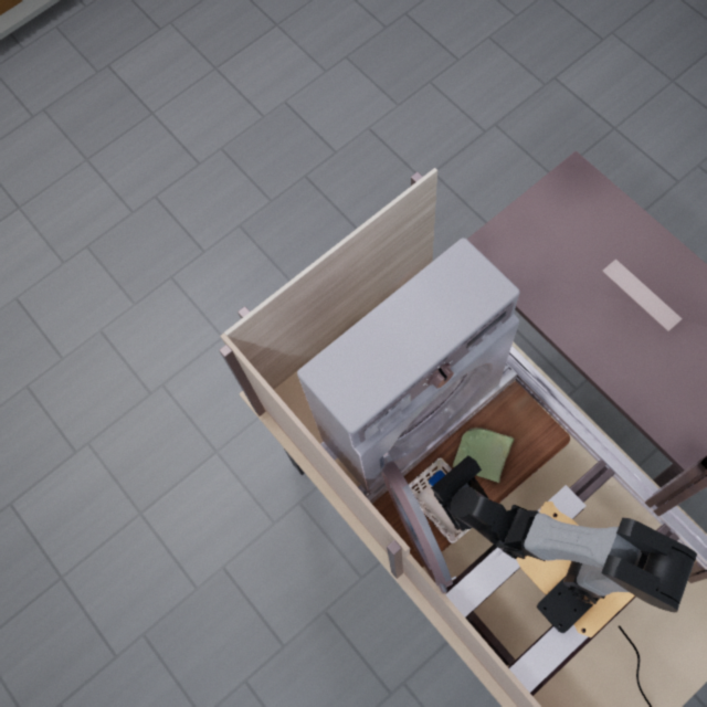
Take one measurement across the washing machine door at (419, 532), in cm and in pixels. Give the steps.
Actual span ≈ 23.9 cm
Opposite edges: (385, 464), (447, 586)
Span in the image = √((447 - 385)² + (586 - 464)²) = 137 px
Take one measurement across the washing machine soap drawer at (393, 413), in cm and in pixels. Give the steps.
Actual span ≈ 10.3 cm
Opposite edges: (364, 438), (410, 399)
Span in the image = √((410 - 364)² + (438 - 399)²) = 60 px
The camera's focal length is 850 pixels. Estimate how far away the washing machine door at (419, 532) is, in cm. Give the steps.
Distance from the camera = focal length × actual span / span in the image = 850 × 23.9 / 137 = 148.3 cm
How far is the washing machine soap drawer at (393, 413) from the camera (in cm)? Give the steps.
Distance from the camera = focal length × actual span / span in the image = 850 × 10.3 / 60 = 145.9 cm
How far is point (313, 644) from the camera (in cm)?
252.8
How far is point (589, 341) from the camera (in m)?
2.028
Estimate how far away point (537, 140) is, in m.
3.088
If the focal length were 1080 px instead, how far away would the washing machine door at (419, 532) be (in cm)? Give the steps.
Distance from the camera = focal length × actual span / span in the image = 1080 × 23.9 / 137 = 188.4 cm
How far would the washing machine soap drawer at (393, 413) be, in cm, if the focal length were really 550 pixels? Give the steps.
Distance from the camera = focal length × actual span / span in the image = 550 × 10.3 / 60 = 94.4 cm
